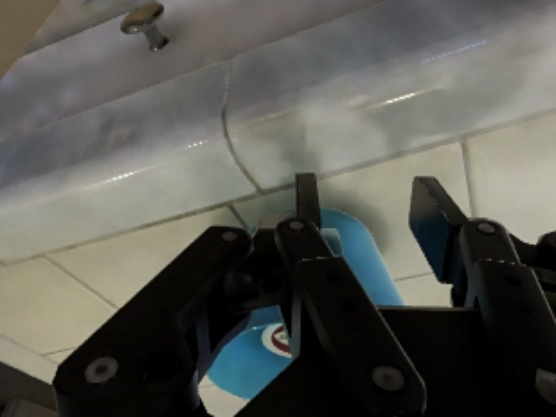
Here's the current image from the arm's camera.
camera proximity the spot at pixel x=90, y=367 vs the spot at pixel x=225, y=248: The spot at pixel x=90, y=367
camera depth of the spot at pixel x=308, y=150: 18.6 centimeters
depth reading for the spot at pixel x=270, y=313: 17.2 centimeters
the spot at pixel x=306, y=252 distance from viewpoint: 11.2 centimeters
